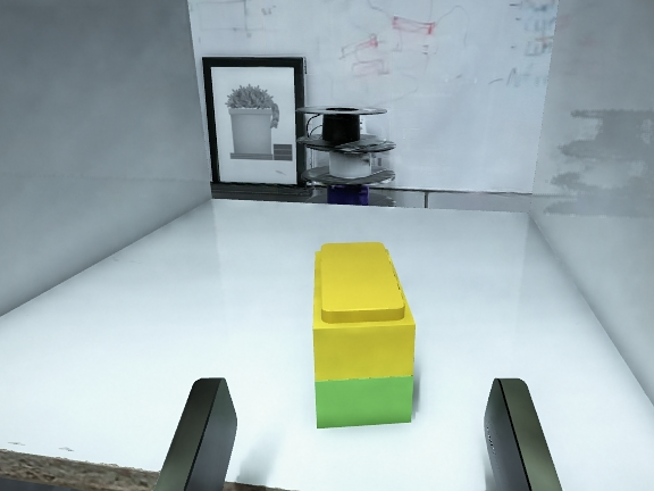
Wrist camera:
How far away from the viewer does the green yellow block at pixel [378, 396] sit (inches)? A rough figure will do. 6
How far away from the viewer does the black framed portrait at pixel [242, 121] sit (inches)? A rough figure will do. 48
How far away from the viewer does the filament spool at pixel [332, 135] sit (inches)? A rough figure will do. 39
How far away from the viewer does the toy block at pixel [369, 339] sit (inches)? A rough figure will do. 6
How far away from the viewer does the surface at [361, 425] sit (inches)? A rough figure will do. 6
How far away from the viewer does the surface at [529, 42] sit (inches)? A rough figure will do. 40
